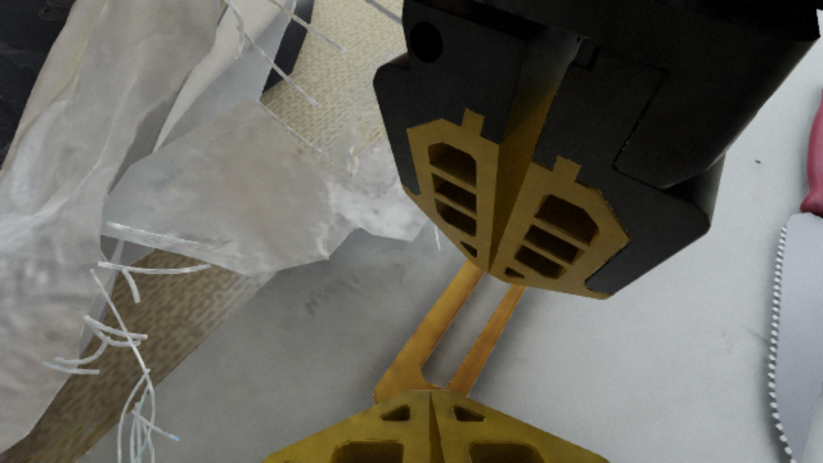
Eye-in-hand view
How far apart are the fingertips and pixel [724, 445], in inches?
Roughly 4.0 inches
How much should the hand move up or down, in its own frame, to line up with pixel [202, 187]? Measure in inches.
Up by 1.5 inches
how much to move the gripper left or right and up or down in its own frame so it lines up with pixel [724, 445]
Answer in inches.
Right by 3.6 inches / down by 1.5 inches
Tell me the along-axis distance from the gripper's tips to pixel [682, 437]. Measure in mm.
Roughly 23 millimeters
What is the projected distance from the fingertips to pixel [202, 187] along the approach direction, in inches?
Roughly 1.7 inches
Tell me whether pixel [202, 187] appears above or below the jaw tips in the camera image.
Above
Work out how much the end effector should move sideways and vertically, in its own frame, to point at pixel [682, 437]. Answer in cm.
Right by 8.0 centimeters / down by 3.8 centimeters
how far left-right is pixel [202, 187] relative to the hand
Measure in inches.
Left by 2.4 inches
